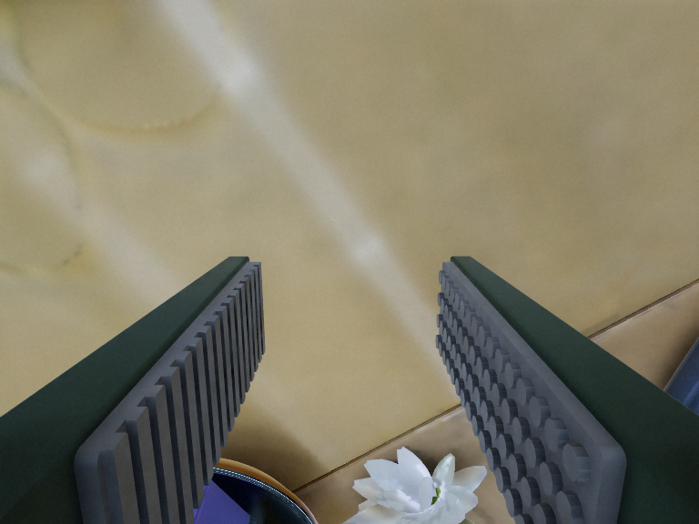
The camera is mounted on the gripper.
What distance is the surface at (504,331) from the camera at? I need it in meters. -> 0.063
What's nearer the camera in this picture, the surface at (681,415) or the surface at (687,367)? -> surface at (681,415)
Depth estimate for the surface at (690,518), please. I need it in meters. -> 0.031
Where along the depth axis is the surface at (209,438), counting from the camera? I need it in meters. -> 0.064
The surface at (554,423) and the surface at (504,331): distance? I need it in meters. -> 0.019
